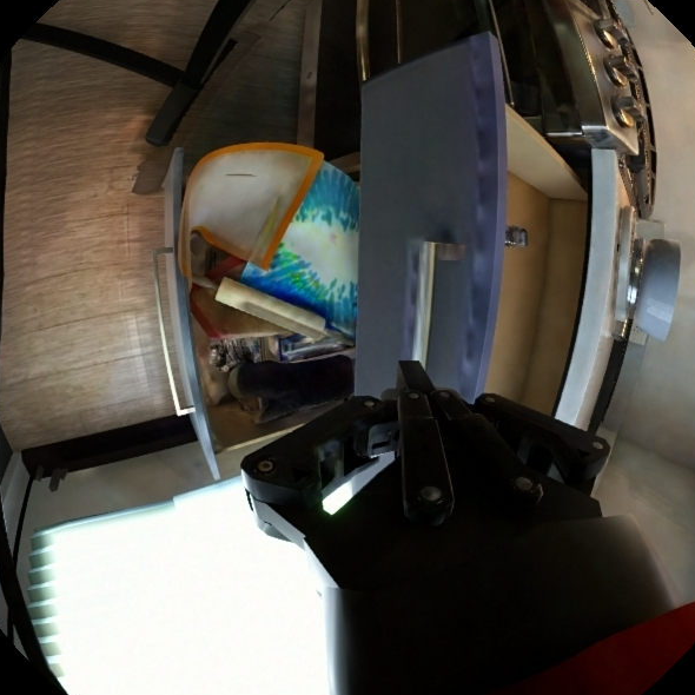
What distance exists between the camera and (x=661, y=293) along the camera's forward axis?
28.6 cm

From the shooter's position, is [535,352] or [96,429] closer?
[535,352]

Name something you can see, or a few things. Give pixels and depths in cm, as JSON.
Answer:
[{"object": "rolling pin", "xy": [270, 309], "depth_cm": 69.2}, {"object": "dark oven mitt", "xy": [302, 382], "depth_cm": 80.1}, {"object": "bowl", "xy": [652, 306], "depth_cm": 30.7}, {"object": "orange edged mat", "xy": [262, 204], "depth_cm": 61.7}]

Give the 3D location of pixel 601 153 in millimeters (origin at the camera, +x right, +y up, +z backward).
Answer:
(351, 269, -270)

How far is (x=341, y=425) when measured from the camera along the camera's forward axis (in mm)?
100

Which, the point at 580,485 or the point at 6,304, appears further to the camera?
the point at 6,304

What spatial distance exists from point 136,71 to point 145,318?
0.710 m

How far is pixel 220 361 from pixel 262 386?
14.0 cm

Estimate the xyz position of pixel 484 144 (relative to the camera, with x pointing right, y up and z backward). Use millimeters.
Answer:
(94, 141, -170)

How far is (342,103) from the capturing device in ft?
2.054

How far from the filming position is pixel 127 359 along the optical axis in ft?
2.521

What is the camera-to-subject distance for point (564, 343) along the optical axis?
569 millimetres

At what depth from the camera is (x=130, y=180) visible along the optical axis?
2.053 feet

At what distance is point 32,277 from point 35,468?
0.593 m

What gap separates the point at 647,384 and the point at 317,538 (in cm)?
115.6

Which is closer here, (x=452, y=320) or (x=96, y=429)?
(x=452, y=320)

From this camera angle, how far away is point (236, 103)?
0.710 metres

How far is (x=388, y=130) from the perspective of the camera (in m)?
0.236
